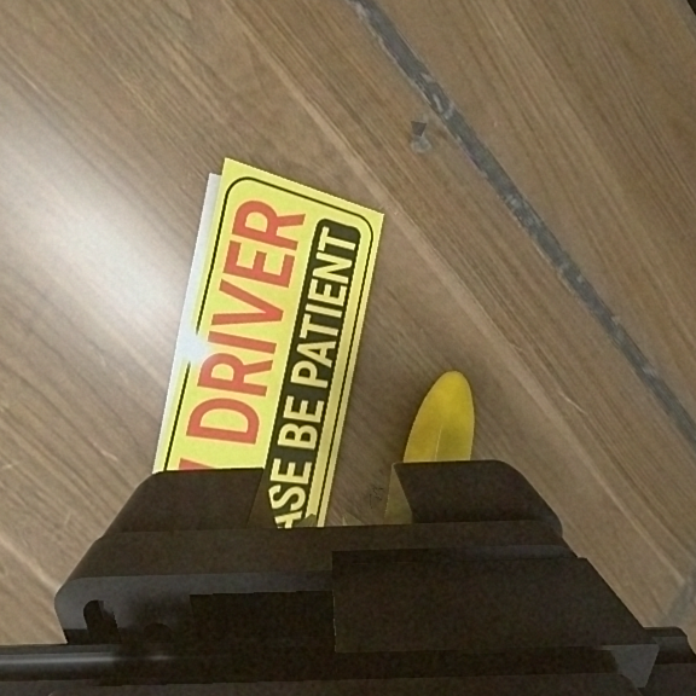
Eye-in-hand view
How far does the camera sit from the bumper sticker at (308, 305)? 0.176 m
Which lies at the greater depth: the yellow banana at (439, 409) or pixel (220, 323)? the yellow banana at (439, 409)
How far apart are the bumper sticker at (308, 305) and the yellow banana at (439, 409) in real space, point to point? 0.098 m
